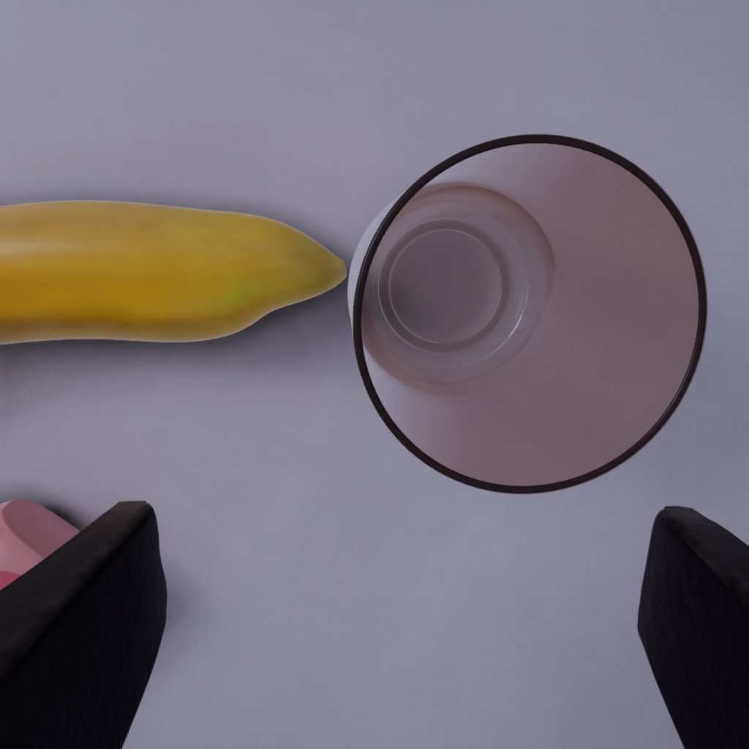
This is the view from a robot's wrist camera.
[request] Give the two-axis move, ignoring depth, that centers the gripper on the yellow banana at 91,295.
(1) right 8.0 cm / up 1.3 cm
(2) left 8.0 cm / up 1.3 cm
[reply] (2)
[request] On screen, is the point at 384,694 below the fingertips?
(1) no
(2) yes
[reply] (2)
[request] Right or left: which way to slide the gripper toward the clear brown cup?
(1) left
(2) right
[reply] (2)
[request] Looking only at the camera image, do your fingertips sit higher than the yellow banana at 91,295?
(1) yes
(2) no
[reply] (2)
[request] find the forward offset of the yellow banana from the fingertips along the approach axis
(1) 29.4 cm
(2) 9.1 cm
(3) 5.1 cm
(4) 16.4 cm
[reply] (2)
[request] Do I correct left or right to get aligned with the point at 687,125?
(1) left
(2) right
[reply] (2)
